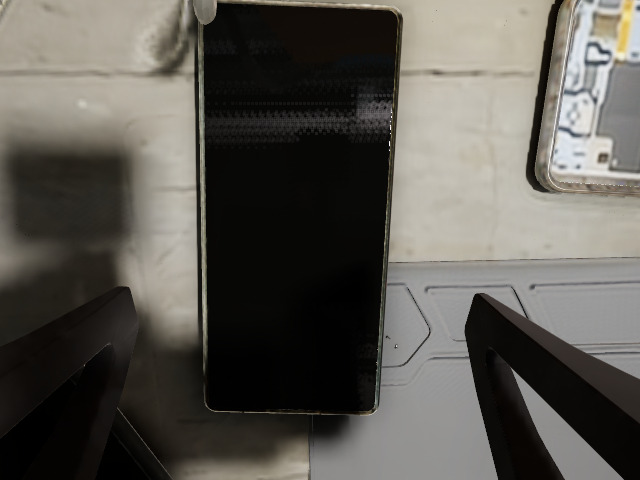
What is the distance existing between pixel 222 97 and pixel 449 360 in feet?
0.495

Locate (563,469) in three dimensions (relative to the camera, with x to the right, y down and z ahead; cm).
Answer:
(12.1, 11.4, 21.7)

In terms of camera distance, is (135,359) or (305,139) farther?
(135,359)

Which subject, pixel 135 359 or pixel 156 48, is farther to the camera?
pixel 135 359

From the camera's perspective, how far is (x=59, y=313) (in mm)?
198

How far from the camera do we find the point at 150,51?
177mm

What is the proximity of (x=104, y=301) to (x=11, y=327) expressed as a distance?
0.440 ft

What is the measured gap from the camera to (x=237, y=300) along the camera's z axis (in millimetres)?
184

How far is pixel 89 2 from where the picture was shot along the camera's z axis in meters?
0.173

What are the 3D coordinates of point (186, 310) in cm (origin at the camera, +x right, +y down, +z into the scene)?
(-6.0, 3.1, 19.9)

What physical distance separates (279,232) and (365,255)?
3.6 cm

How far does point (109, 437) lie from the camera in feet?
0.651

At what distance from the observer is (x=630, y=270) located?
0.195m

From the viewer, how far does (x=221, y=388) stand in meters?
0.192

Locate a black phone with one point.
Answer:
(276, 107)

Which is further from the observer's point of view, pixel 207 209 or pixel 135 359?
pixel 135 359

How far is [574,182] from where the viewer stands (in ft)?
0.602

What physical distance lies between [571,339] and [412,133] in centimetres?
12.1
